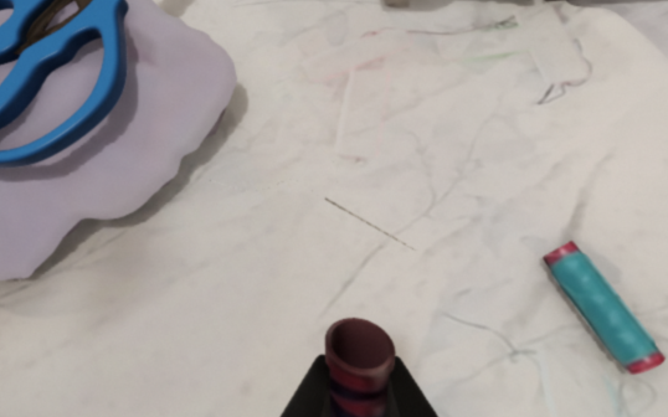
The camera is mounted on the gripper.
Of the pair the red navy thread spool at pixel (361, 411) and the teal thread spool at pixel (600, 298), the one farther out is the teal thread spool.
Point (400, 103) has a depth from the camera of 25 cm.
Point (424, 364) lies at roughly 19 cm from the camera.
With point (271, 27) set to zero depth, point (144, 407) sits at -9 cm.
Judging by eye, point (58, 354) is 20 cm from the camera.
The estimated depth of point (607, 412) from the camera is 18 cm.
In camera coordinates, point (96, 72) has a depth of 21 cm.
